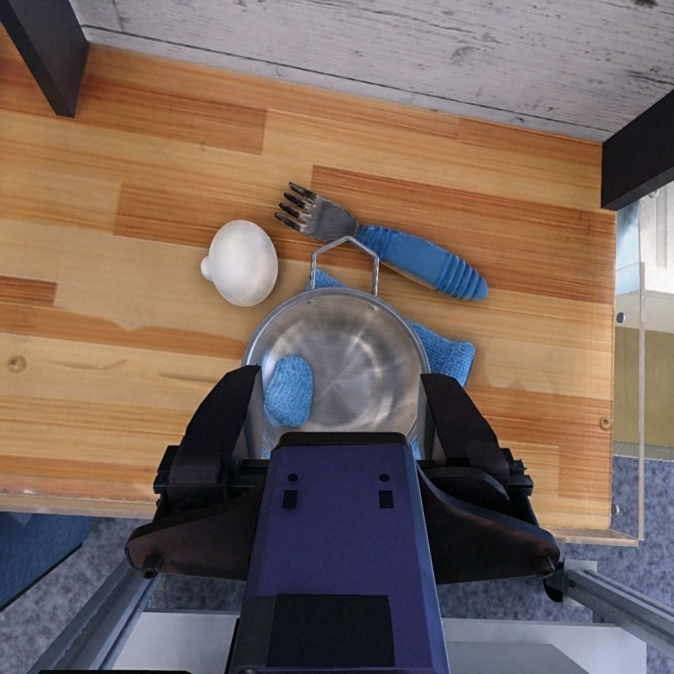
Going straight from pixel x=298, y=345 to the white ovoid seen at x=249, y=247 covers 0.06 metres.
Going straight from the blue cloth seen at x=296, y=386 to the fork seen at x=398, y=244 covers 0.10 metres.
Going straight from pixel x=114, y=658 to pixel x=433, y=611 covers 0.49 metres.
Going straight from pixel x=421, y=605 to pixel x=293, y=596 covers 0.02 metres.
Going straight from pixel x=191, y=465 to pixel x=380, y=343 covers 0.17 metres.
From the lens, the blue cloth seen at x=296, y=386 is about 0.28 metres away.
